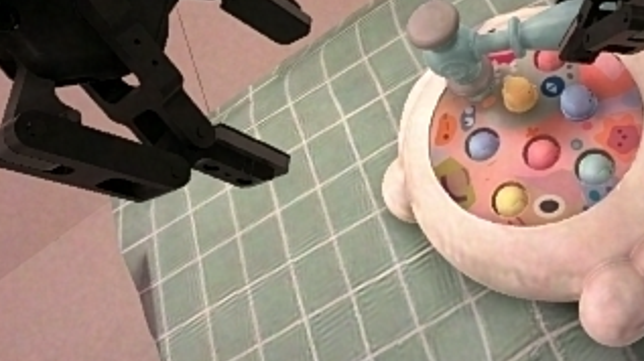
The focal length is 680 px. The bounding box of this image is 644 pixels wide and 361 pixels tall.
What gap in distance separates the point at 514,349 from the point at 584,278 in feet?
0.216

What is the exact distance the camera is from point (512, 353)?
0.419m

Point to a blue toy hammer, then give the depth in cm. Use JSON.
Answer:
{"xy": [439, 51], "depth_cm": 40.7}

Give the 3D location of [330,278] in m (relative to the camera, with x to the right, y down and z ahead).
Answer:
(0.008, 0.070, 0.517)

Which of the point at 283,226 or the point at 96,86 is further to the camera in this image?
the point at 283,226

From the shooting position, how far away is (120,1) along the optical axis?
0.236 m

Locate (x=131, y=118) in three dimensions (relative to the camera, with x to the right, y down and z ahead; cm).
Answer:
(-6.9, -2.4, 26.0)

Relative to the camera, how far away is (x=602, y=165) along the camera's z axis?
0.385m

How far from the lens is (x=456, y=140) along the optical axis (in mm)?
449

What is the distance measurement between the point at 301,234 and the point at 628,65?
0.904ft

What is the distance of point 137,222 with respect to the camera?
0.649m

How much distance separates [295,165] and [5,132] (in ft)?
1.211

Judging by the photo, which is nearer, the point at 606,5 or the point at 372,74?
the point at 606,5

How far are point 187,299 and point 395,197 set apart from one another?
200 mm

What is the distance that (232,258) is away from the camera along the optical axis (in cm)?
57.3

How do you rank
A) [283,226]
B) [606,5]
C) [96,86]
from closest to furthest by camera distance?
[96,86] → [606,5] → [283,226]

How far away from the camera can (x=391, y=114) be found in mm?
547

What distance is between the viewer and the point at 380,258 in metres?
0.501
